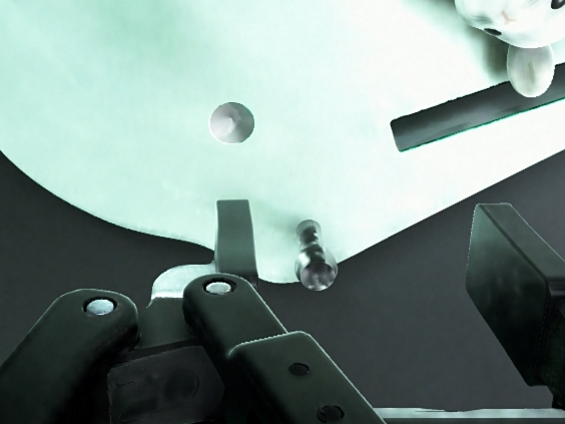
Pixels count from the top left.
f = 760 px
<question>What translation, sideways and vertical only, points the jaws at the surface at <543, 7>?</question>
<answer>Right by 4.2 cm, up by 4.8 cm.</answer>
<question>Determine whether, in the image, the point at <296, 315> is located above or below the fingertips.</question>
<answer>Below.</answer>
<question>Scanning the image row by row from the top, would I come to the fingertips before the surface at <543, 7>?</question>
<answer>No.</answer>
